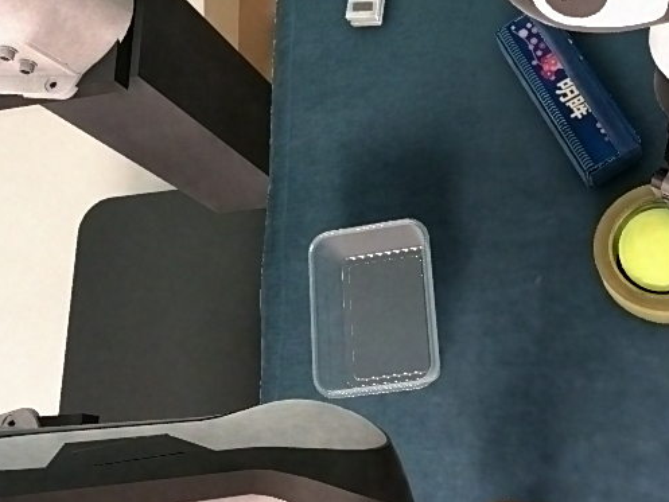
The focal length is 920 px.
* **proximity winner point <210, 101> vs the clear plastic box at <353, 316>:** the clear plastic box at <353, 316>
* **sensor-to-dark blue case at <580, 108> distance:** 76.0 centimetres
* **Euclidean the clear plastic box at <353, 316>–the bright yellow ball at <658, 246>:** 27.4 centimetres
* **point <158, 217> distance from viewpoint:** 161.2 centimetres
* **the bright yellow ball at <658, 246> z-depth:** 68.2 centimetres
